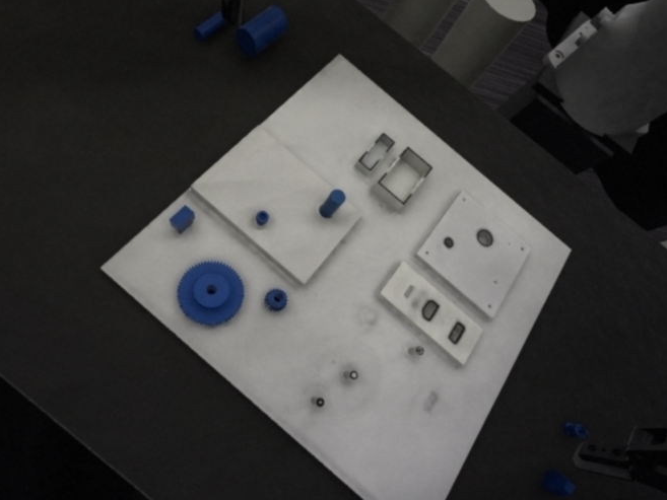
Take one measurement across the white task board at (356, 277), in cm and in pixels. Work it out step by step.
Real size ≈ 38.0 cm
Edges: (221, 158), (495, 399)
Size in pixels = √((495 − 221)² + (399 − 158)²) = 365 px
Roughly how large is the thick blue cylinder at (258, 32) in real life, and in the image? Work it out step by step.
Real size ≈ 6.5 cm
Edges: (239, 47), (284, 14)
Size in pixels = √((284 − 239)² + (47 − 14)²) = 56 px
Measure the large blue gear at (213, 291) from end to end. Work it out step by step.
Real size ≈ 6.1 cm
Edges: (178, 303), (242, 282)
Size in pixels = √((242 − 178)² + (303 − 282)²) = 67 px
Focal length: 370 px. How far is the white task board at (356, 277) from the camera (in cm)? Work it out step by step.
Distance = focal length × real size / size in pixels = 370 × 38.0 / 365 = 38.5 cm
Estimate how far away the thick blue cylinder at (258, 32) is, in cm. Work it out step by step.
Distance = focal length × real size / size in pixels = 370 × 6.5 / 56 = 42.9 cm
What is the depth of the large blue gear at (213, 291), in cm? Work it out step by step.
Distance = focal length × real size / size in pixels = 370 × 6.1 / 67 = 33.7 cm
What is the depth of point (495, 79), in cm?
161.4
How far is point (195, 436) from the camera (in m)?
0.32
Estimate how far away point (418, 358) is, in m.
0.38
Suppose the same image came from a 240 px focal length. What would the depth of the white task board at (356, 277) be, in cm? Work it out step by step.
Distance = focal length × real size / size in pixels = 240 × 38.0 / 365 = 25.0 cm
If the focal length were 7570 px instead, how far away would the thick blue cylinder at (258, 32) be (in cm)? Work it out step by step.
Distance = focal length × real size / size in pixels = 7570 × 6.5 / 56 = 878.7 cm
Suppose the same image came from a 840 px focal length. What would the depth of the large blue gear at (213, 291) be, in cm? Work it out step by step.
Distance = focal length × real size / size in pixels = 840 × 6.1 / 67 = 76.5 cm
